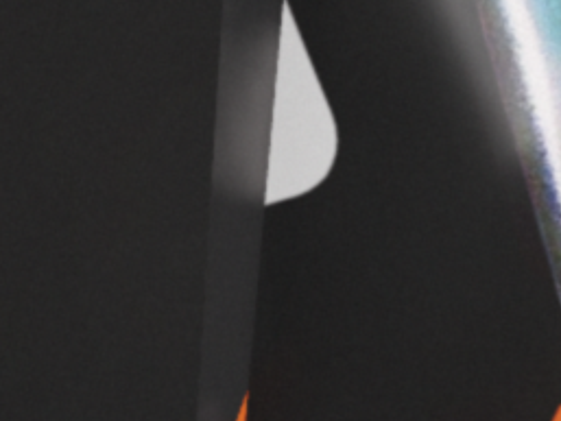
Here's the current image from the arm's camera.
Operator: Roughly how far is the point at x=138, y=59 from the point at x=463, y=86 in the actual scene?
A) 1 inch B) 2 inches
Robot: B) 2 inches
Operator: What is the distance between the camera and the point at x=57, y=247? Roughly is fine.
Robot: 3 inches
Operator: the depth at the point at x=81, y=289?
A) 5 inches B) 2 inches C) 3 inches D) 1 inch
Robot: C) 3 inches
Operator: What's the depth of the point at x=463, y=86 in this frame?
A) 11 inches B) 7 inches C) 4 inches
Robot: C) 4 inches
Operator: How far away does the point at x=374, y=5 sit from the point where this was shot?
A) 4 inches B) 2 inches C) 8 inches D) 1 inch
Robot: A) 4 inches
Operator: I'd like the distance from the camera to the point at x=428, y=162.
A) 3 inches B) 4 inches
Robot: B) 4 inches
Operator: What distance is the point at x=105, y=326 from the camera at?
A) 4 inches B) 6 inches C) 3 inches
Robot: C) 3 inches
